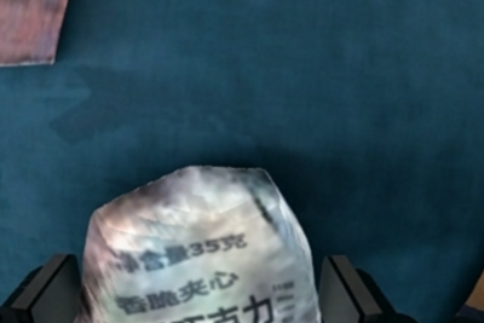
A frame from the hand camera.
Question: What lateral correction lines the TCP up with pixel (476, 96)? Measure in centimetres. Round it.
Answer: right 12 cm

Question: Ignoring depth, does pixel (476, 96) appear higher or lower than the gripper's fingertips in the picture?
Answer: higher

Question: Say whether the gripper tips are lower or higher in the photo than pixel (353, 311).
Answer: higher

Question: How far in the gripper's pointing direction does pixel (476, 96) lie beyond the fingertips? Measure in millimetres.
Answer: 17 mm

